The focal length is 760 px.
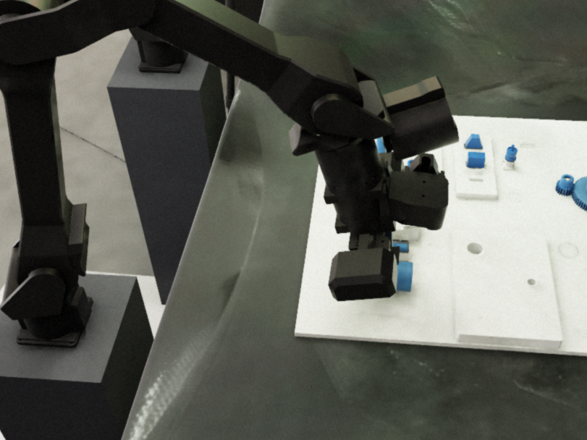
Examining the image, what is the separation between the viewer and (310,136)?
68.3 centimetres

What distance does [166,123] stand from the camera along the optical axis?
1.177 metres

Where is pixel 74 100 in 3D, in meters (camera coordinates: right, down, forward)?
(-0.681, -0.372, 2.380)

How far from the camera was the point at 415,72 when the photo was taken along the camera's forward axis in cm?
113.3

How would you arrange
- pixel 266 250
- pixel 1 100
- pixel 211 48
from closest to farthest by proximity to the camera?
pixel 211 48 < pixel 266 250 < pixel 1 100

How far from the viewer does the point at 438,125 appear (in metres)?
0.674

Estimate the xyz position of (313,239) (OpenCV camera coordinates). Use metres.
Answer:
(0.024, 0.022, 0.892)

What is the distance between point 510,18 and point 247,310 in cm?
71.5

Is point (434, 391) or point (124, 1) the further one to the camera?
point (434, 391)

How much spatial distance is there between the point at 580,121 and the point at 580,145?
5.1 cm

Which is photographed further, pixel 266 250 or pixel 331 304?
pixel 266 250

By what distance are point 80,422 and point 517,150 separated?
628 millimetres

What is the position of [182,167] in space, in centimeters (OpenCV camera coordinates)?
(-17.9, -8.5, 123.9)

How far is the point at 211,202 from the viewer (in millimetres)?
953

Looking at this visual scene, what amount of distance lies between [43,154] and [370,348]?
0.373 meters

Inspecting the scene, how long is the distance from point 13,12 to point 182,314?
1.274 feet

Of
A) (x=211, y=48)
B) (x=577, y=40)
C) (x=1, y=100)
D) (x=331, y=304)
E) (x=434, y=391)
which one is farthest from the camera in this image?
(x=1, y=100)

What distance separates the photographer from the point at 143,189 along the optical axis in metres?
1.286

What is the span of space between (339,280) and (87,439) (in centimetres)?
36.6

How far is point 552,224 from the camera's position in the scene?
89.3 cm

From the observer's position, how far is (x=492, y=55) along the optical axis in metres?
1.159

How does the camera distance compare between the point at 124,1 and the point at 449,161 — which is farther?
the point at 449,161

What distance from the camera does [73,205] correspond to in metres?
0.751
